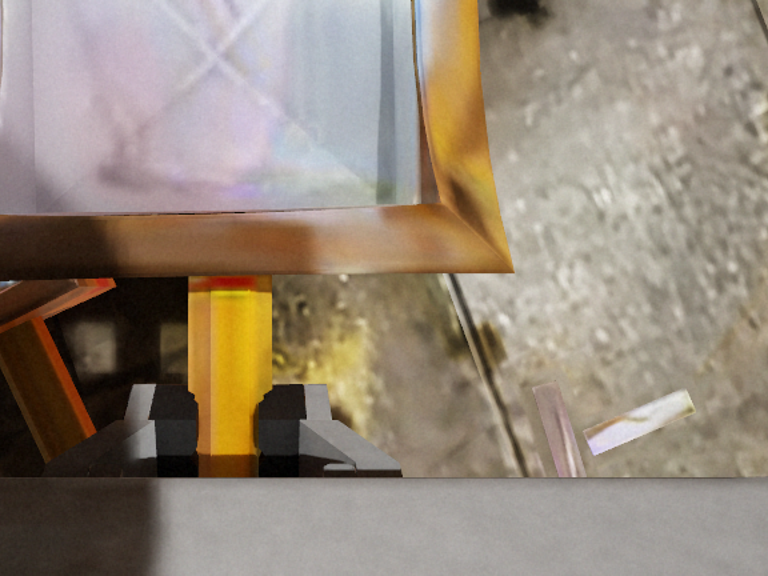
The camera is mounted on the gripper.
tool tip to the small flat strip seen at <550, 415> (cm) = 25
